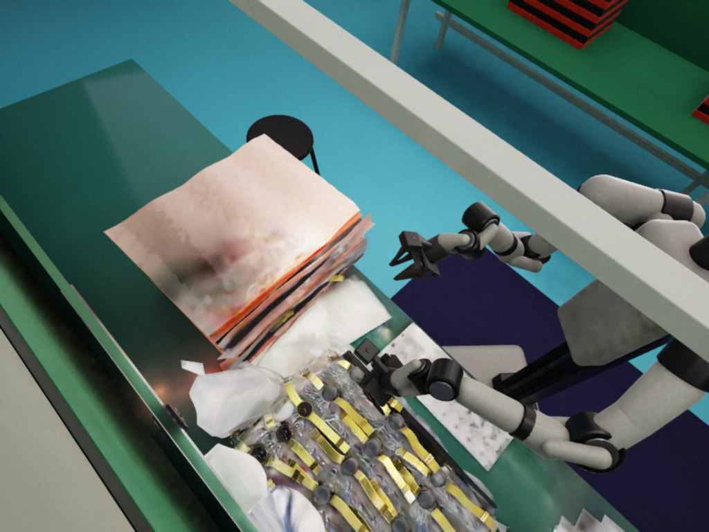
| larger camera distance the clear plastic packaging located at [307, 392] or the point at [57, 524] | The clear plastic packaging located at [307, 392]. |
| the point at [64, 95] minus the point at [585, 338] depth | 0.56 metres. |
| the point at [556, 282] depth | 2.31 metres. |
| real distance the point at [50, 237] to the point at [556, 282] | 2.31 metres. |
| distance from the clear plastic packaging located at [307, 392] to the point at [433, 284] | 1.33 metres. |
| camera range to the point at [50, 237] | 1.28 metres. |
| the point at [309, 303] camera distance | 1.16 metres. |
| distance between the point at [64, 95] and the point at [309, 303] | 1.31 metres. |
